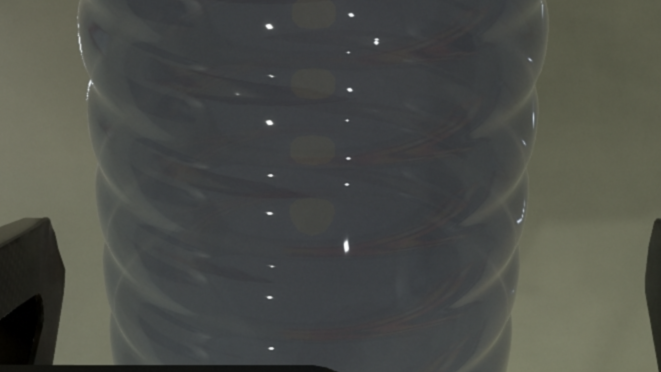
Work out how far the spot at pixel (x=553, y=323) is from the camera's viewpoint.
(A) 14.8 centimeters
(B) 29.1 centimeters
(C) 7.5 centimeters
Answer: B
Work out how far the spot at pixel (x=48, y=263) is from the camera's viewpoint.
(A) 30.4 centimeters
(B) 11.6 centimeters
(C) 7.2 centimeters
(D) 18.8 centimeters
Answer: D
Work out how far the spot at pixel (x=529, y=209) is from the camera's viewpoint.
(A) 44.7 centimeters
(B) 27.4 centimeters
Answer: B
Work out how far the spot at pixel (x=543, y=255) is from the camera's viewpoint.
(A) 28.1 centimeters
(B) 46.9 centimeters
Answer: A
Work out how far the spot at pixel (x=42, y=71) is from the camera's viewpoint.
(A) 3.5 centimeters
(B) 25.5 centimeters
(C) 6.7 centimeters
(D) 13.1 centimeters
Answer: B
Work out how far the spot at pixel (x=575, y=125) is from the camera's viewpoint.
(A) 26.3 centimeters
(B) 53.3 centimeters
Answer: A
